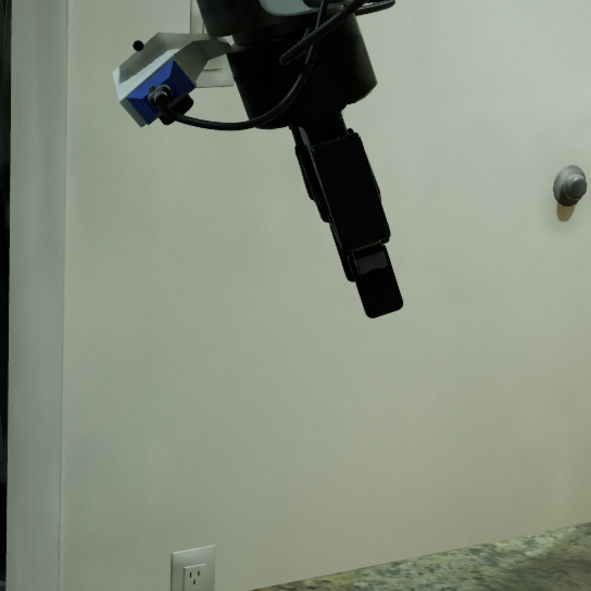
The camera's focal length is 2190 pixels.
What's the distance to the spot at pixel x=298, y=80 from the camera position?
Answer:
1109mm
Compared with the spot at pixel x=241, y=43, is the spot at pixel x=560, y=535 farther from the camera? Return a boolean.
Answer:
true
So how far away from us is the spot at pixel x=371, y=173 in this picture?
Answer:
1160mm
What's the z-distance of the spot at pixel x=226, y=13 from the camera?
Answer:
1175mm
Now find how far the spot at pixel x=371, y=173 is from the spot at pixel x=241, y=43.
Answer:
107mm
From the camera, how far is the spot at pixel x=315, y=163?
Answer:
1158mm
